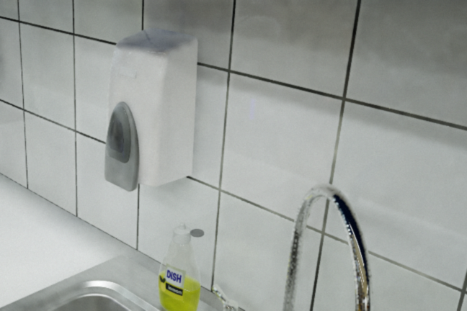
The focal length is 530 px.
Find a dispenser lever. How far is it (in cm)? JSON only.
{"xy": [126, 166], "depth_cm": 84.4}
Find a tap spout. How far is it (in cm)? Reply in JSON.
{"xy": [349, 225], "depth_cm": 52.8}
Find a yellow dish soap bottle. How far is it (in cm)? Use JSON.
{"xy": [176, 267], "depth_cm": 84.2}
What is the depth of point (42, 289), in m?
0.913
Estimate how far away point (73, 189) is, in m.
1.161
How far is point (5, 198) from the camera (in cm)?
123.6
